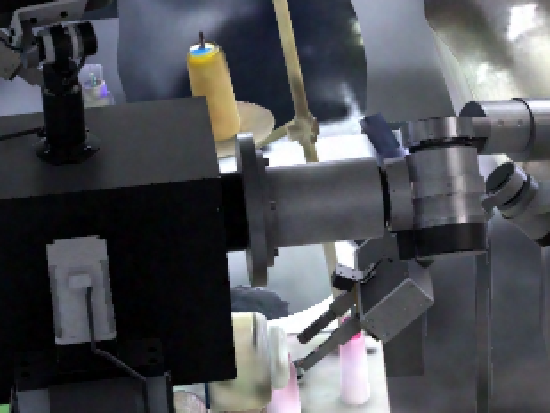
[request] Need depth of the thread stand at pixel [303, 129] from the camera. (in metres) Roughly is fine.
[reply] 3.4 meters.
[request] Work out how far the pale pink cylinder at pixel [351, 394] is from the camera's viewpoint. (in metres) Roughly is fine.
[reply] 3.5 meters.
[request] I want to know how far the spot at pixel [481, 137] is from the camera. (in metres) Roughly is fine.
[reply] 2.9 meters.
[request] Report the depth value at the spot at pixel [296, 330]. (in metres) Roughly is fine.
[reply] 3.6 meters.
[request] Estimate depth: the spot at pixel [177, 381]. (in metres) Roughly is fine.
[reply] 2.9 meters.
[request] Taking depth into account, what's the distance between the pale pink cylinder at pixel [351, 394] and the thread stand at pixel [303, 129]? (in metres) Roughly is fine.
[reply] 0.3 meters.
[request] Say the depth of the spot at pixel [59, 203]. (in metres) Roughly is fine.
[reply] 2.7 meters.
